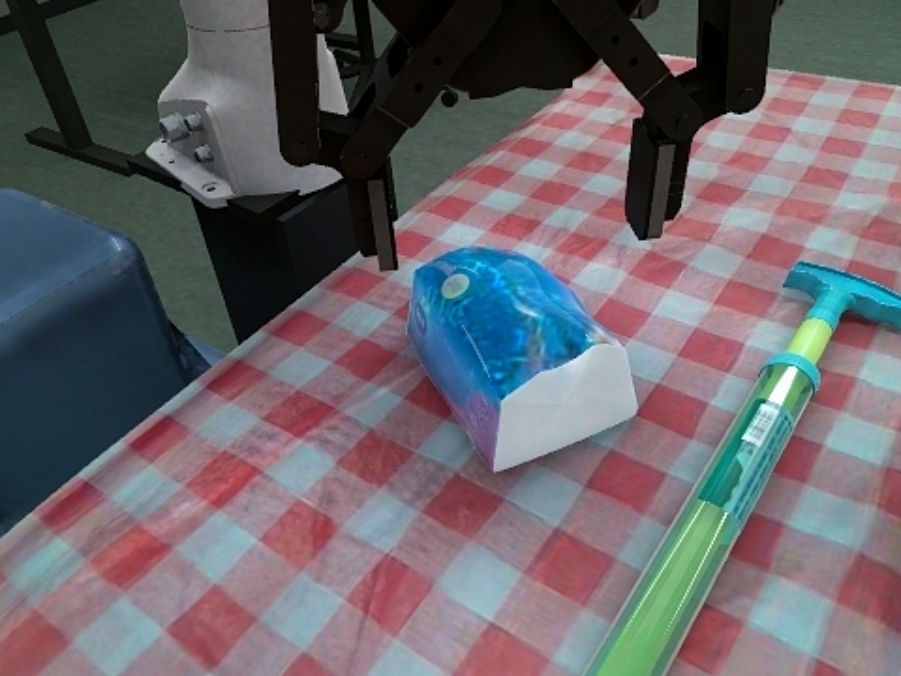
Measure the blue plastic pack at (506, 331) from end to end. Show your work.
Physical size ≈ 13.5 cm
Edge pixels: (454, 250), (576, 440)
Size in the image = √((576 − 454)² + (440 − 250)²) = 226 px
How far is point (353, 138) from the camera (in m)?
0.23
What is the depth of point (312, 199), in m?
0.67
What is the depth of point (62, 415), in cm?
59.1
